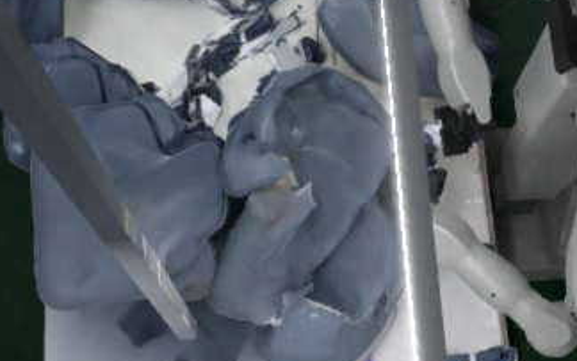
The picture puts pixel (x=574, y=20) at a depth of 2.03 m.
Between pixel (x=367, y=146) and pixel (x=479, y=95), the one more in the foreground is pixel (x=479, y=95).
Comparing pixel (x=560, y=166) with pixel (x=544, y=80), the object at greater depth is pixel (x=560, y=166).
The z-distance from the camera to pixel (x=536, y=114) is 2.30 m.
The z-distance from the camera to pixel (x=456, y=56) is 2.15 m.
